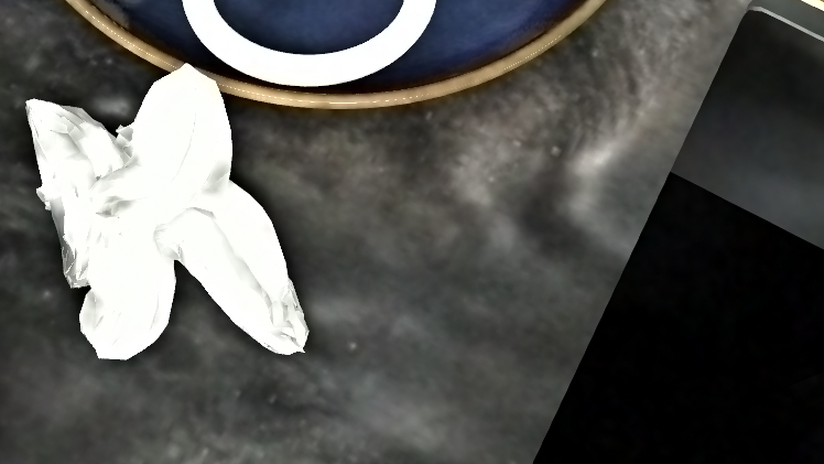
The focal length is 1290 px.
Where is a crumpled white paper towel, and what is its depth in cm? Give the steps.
Location: (221, 230)
Opposite edges: (63, 259), (253, 198)
Size in pixels = sqrt((253 - 63)^2 + (259 - 198)^2) = 200 px
Physical size: about 5.6 cm
Distance from the camera = focal length * physical size / size in pixels = 1290 * 5.6 / 200 = 36.1 cm
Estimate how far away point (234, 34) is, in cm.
36.3
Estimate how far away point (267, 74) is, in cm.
36.3
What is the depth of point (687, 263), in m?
0.875
